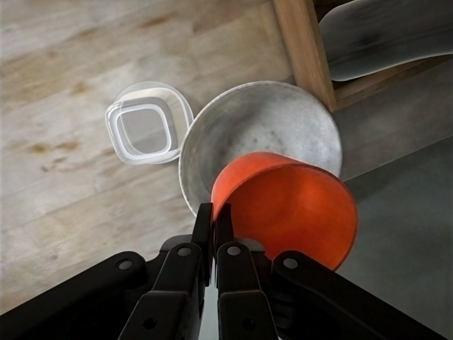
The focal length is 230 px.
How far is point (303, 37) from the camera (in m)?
0.18
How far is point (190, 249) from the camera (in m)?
0.08
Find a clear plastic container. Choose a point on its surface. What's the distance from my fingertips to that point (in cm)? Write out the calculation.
Where the fingertips would meet: pixel (215, 220), depth ≈ 12.7 cm
Clear plastic container: pixel (143, 107), depth ≈ 16.4 cm
Forward = object depth - fingertip depth = 16.4 - 12.7 = 3.7 cm
Right of the fingertips ≈ -5.2 cm
Down from the fingertips ≈ -7.1 cm
Total distance = √(forward² + right² + down²) = √(3.7² + (-5.2)² + (-7.1)²) = 9.5 cm
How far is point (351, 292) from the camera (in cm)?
6.3
